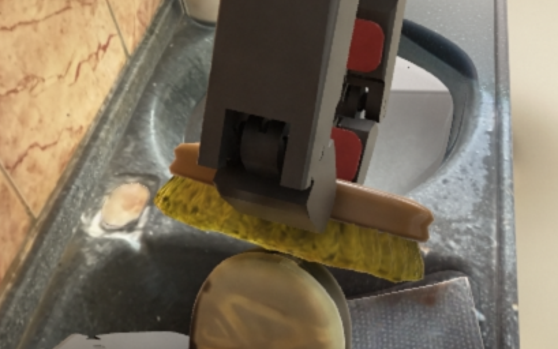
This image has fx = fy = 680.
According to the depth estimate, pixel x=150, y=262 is 0.896 m from the camera.
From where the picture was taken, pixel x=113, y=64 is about 1.036 m away.
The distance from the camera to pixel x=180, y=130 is 1.097 m.
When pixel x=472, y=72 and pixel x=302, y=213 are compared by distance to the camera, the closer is pixel x=302, y=213.
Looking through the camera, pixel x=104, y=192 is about 0.962 m away.
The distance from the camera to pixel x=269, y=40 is 0.229 m.
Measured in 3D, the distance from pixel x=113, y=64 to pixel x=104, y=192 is 0.201 m.
